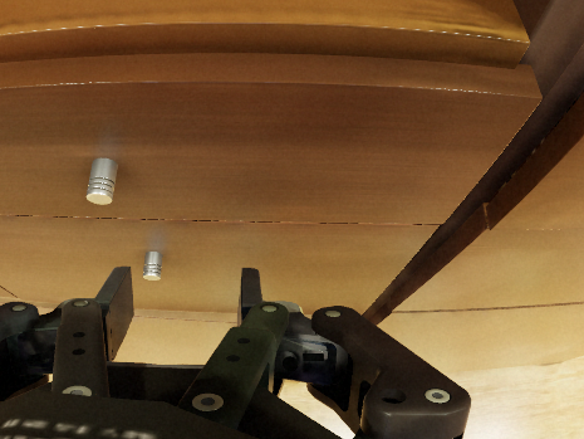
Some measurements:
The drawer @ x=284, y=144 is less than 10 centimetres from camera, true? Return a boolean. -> false
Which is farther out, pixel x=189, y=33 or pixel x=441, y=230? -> pixel x=441, y=230
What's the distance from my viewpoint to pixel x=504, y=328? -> 61.7 centimetres
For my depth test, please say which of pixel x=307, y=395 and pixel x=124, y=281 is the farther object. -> pixel x=307, y=395
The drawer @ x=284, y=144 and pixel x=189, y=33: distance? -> 6.2 centimetres
